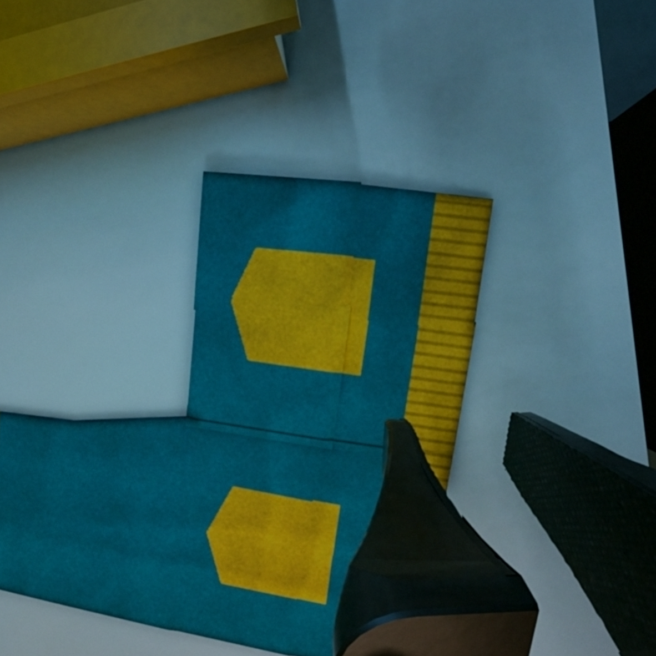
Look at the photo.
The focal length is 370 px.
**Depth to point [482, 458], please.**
About 8.5 inches

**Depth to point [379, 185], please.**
About 8.4 inches

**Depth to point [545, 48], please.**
About 7.9 inches

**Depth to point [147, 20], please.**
About 6.2 inches

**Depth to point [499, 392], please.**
About 8.4 inches

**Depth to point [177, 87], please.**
About 8.0 inches

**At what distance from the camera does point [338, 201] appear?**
About 7.9 inches

